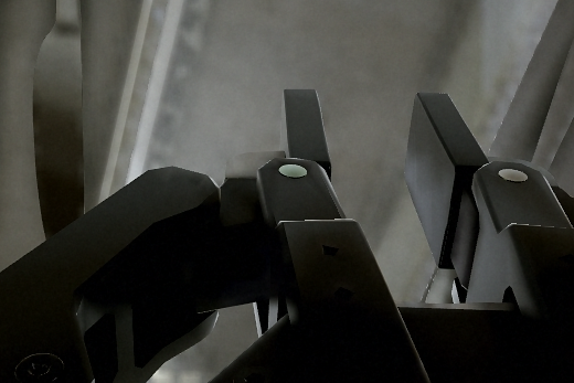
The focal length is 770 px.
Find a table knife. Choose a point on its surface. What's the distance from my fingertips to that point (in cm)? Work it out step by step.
Where the fingertips would meet: pixel (358, 133), depth ~ 17.2 cm
Table knife: pixel (53, 70), depth ~ 30.0 cm
Ahead = object depth - fingertip depth = 30.0 - 17.2 = 12.8 cm
Right of the fingertips ~ -9.8 cm
Down from the fingertips ~ -2.9 cm
Straight-line distance = sqrt(ahead**2 + right**2 + down**2) = sqrt(12.8**2 + (-9.8)**2 + (-2.9)**2) = 16.4 cm
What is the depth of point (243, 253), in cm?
12.4
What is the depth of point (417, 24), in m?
0.292
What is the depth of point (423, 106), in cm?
15.9
